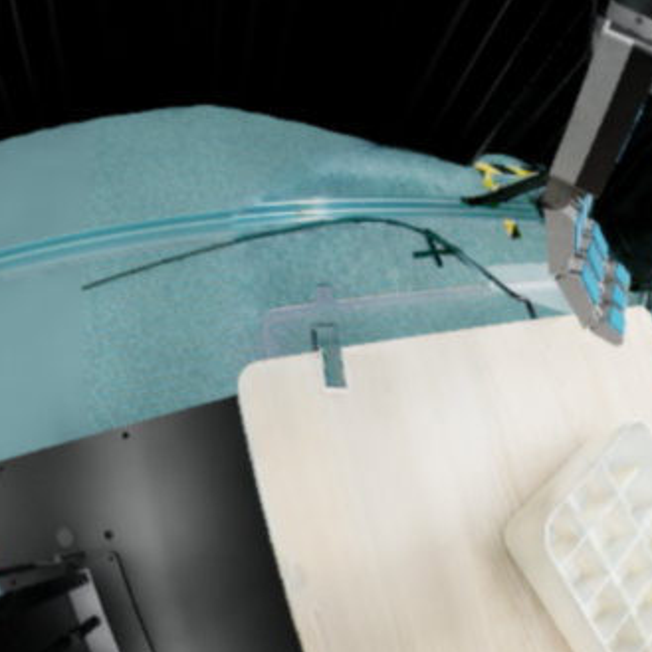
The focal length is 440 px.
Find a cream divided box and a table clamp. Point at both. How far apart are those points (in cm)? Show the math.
Cream divided box: at (615, 595), depth ≈ 38.0 cm
Table clamp: at (320, 333), depth ≈ 41.5 cm
Difference across the image ≈ 41.0 cm
Depth difference = 41.5 - 38.0 = 3.5 cm
Distance = √(difference across the image² + depth difference²) = √(41.0² + 3.5²) = 41.1 cm
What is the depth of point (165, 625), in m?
0.520
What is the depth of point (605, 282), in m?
0.379
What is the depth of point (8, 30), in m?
0.687
